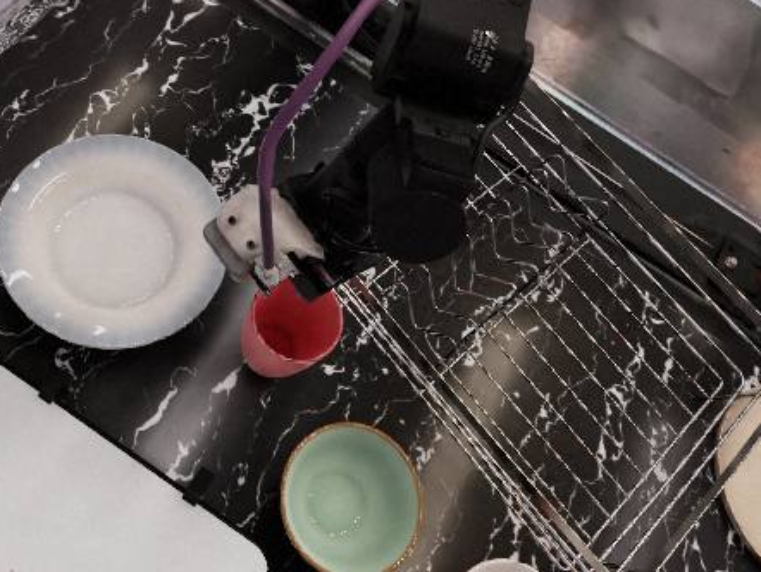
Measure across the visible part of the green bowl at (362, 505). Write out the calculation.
Physical size ≈ 12.2 cm
Opposite edges: (279, 502), (423, 502)
Apparent size = 423 - 279 = 144 px
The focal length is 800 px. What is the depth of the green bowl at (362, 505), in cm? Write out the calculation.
Depth = focal length · physical size / apparent size = 800 · 12.2 / 144 = 67.8 cm
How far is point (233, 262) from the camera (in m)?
0.507
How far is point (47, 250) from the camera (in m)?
0.740
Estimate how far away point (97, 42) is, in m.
0.864
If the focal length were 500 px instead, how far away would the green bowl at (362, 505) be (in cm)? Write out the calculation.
Depth = focal length · physical size / apparent size = 500 · 12.2 / 144 = 42.4 cm
